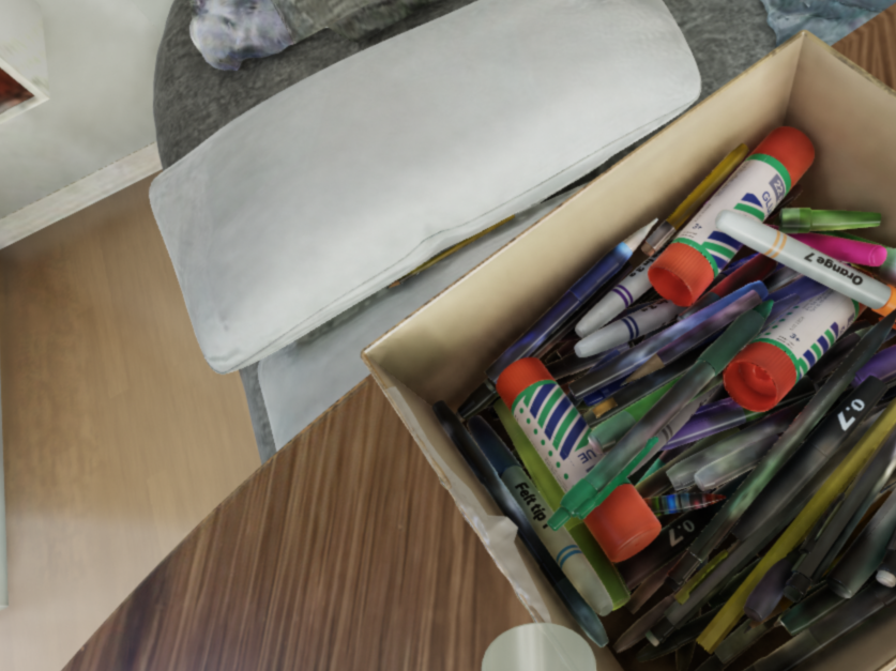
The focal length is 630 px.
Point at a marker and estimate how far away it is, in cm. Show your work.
Location: (758, 235)
Opposite edges: (717, 215), (887, 300)
Apparent size = √((887 − 717)² + (300 − 215)²) = 190 px
Real size ≈ 8.7 cm
Distance from the camera = focal length × real size / apparent size = 630 × 8.7 / 190 = 28.8 cm
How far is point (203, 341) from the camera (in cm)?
70.2
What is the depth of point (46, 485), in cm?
158.7
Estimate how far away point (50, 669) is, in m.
1.41
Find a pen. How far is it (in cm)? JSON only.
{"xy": [607, 483], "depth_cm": 24.7}
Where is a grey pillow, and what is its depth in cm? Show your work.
Location: (290, 172)
Opposite edges: (177, 277), (665, 4)
Apparent size = √((665 − 177)² + (277 − 4)²) = 559 px
Real size ≈ 67.9 cm
Distance from the camera = focal length × real size / apparent size = 630 × 67.9 / 559 = 76.5 cm
